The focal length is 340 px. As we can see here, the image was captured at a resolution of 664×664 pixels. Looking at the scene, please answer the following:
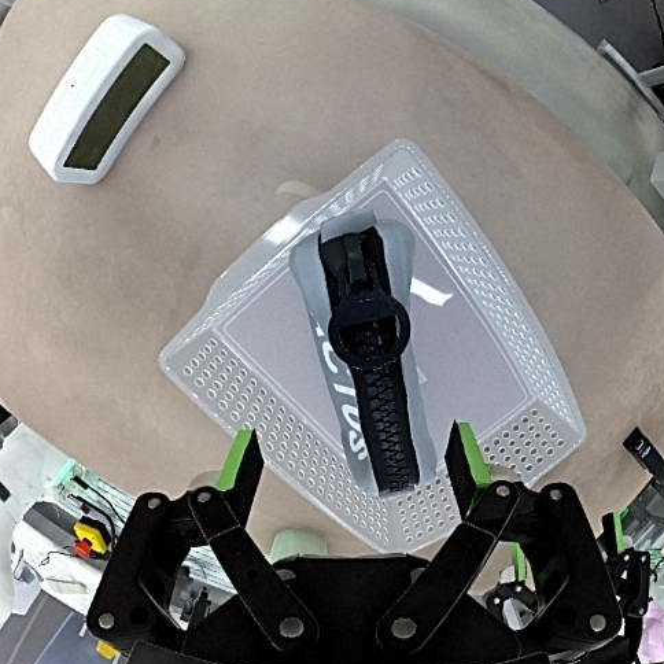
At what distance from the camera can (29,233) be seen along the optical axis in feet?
0.810

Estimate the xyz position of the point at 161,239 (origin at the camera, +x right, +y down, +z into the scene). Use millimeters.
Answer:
(-144, -78, 254)

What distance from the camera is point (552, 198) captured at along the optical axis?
23.7 cm

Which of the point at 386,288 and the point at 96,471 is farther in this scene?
the point at 96,471

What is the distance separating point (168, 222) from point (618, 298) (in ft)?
1.445

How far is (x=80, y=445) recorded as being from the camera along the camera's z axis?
334 mm

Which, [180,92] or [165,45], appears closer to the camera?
[165,45]

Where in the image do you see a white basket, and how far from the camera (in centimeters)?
[486,380], 29.1 centimeters

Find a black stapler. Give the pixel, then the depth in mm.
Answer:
(656, 461), 288 mm

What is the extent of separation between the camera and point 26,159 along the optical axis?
220mm

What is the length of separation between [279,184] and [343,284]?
0.121m

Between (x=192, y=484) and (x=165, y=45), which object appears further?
(x=165, y=45)

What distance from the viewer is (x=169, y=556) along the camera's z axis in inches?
3.75

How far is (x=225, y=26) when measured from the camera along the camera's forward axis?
19.1 centimetres

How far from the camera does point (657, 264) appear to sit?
0.818ft

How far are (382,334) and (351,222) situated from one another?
0.209ft

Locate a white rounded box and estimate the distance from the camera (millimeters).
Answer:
(91, 100), 153 millimeters

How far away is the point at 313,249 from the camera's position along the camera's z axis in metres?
0.183

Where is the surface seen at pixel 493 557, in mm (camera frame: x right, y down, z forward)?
(248, 346, 397)

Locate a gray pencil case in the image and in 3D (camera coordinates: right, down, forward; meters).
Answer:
(382, 405), at (0.029, 0.042, 0.190)

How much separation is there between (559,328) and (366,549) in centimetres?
35.0
